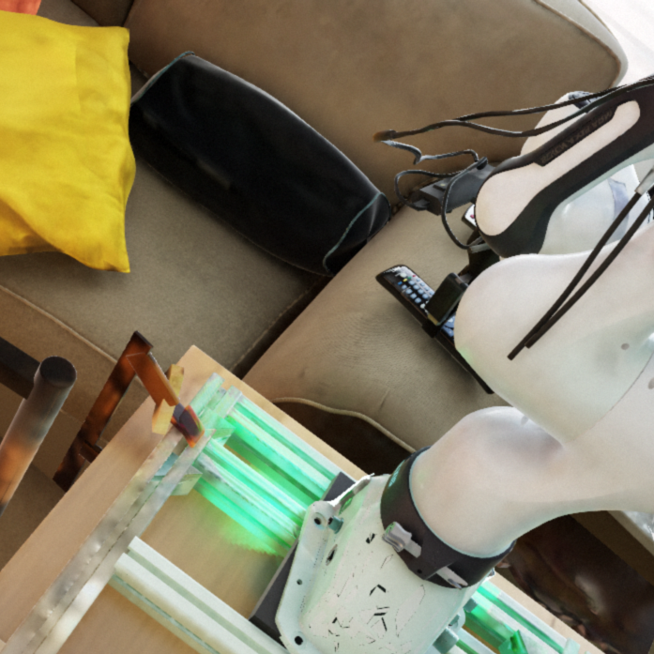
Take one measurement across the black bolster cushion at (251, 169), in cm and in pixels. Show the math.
Real span ≈ 20.7 cm
Opposite edges: (217, 216), (294, 113)
Apparent span = √((294 - 217)² + (216 - 113)²) = 129 px
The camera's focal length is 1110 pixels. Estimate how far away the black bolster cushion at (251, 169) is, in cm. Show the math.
Depth = focal length · real span / apparent span = 1110 · 20.7 / 129 = 178.1 cm
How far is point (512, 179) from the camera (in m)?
1.096
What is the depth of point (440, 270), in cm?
151.7
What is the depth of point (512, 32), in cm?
170.7
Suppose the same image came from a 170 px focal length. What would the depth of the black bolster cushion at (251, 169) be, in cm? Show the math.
Depth = focal length · real span / apparent span = 170 · 20.7 / 129 = 27.3 cm
